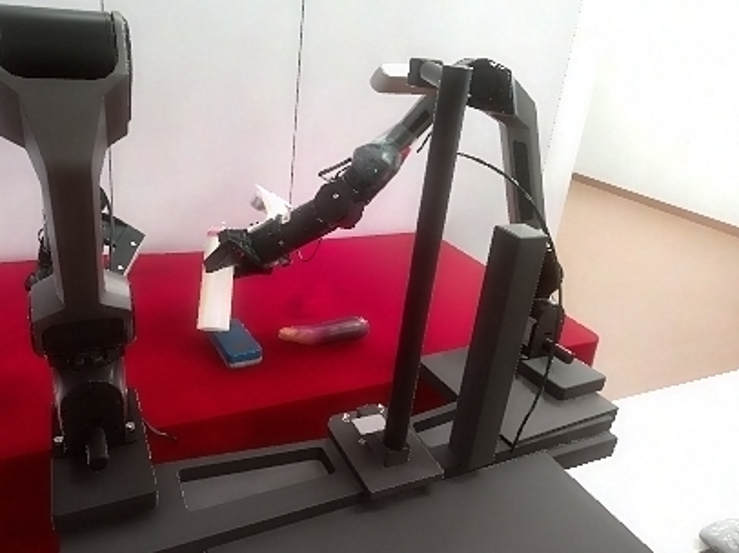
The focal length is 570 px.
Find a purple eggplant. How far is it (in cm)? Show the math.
Location: (321, 337)
Edges: (288, 340), (369, 326)
Apparent size = sqrt((369 - 288)**2 + (340 - 326)**2) = 82 px
Real size ~ 14.1 cm
Distance = focal length * real size / apparent size = 570 * 14.1 / 82 = 98.0 cm
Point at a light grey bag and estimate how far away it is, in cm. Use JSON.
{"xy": [732, 535], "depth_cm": 111.8}
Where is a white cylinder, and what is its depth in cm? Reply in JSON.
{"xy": [210, 302], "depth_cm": 87.9}
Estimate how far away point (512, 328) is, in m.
0.59
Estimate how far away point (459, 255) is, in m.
1.43
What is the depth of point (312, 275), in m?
1.23
